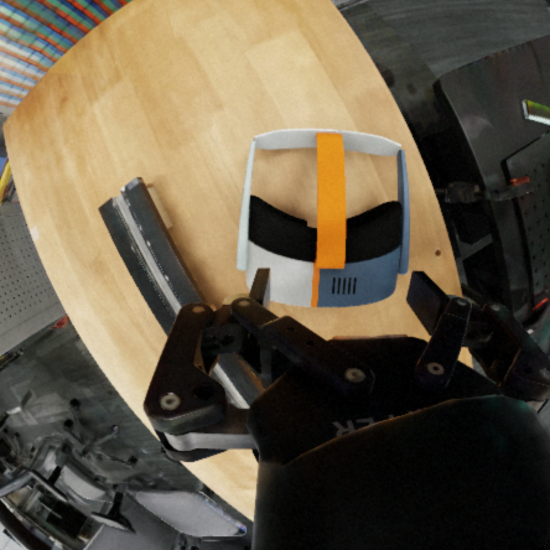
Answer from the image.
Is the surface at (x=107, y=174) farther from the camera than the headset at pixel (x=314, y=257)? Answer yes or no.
yes
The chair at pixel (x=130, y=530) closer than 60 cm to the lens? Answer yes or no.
no
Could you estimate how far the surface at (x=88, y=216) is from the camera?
It's 33.7 cm away.
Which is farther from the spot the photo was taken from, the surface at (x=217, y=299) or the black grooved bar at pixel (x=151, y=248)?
The surface at (x=217, y=299), it's more distant.
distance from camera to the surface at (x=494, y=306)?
It's about 10.3 cm away.
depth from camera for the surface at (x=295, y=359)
About 8.2 cm from the camera.
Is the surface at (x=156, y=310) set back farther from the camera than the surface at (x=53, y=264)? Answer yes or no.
no
